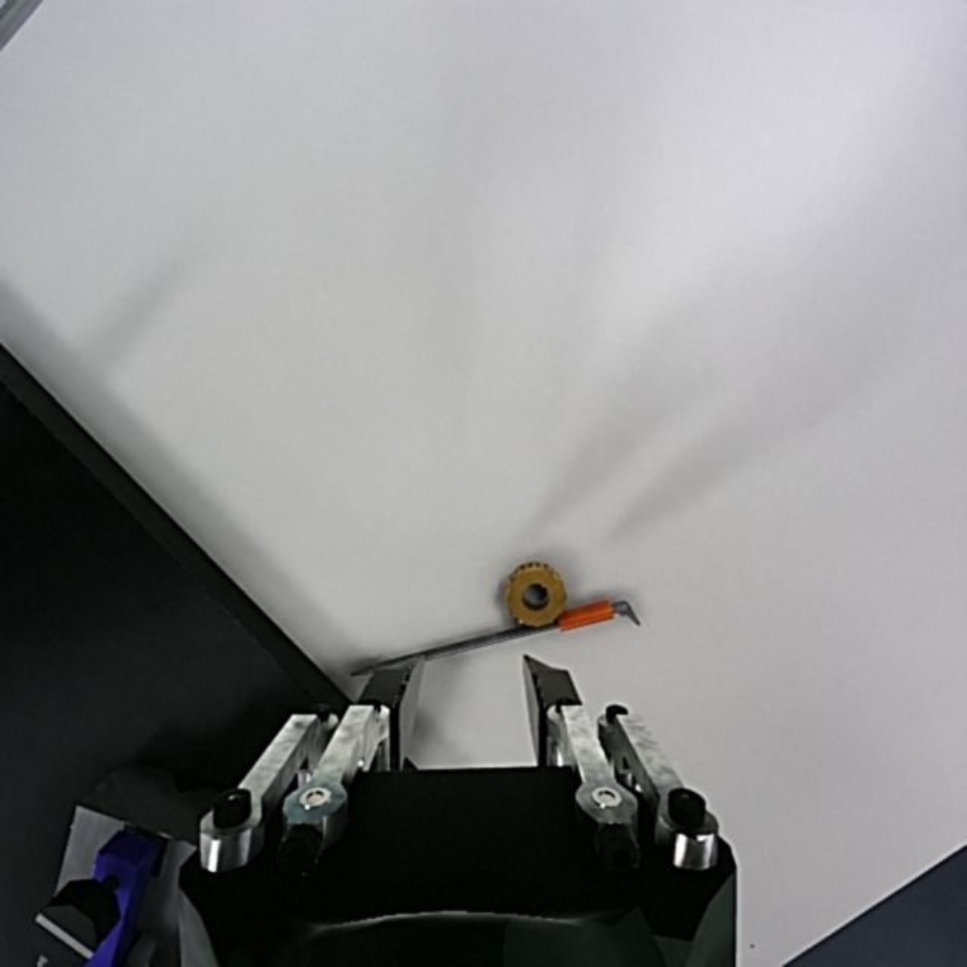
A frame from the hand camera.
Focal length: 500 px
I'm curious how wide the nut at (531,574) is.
Around 2.8 cm.
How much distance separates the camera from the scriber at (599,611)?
Around 23.7 cm.
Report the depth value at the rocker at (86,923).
Around 17.8 cm.
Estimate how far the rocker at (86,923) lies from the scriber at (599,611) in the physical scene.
Around 22.5 cm.
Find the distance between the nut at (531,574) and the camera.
Around 23.4 cm.
